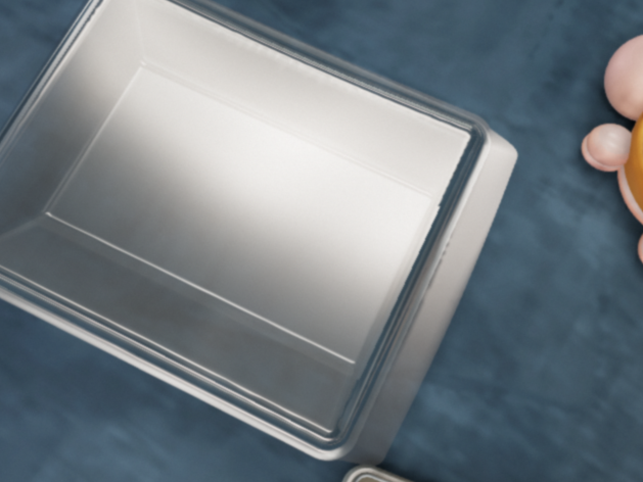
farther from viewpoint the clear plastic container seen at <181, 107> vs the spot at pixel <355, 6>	The spot at pixel <355, 6>.
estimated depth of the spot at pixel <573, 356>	0.298 m.
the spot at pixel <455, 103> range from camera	0.327 m.
